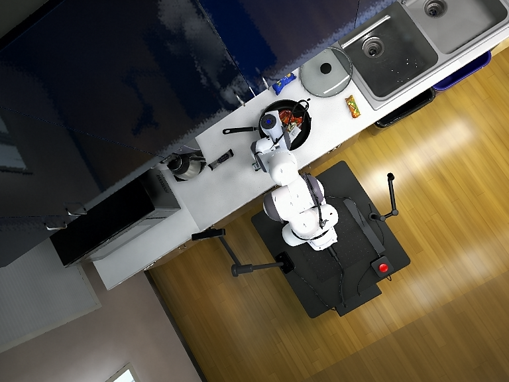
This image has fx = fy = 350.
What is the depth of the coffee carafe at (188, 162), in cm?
188.8
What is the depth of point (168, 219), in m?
2.00
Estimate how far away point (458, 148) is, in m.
2.52
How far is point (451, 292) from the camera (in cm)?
249.1
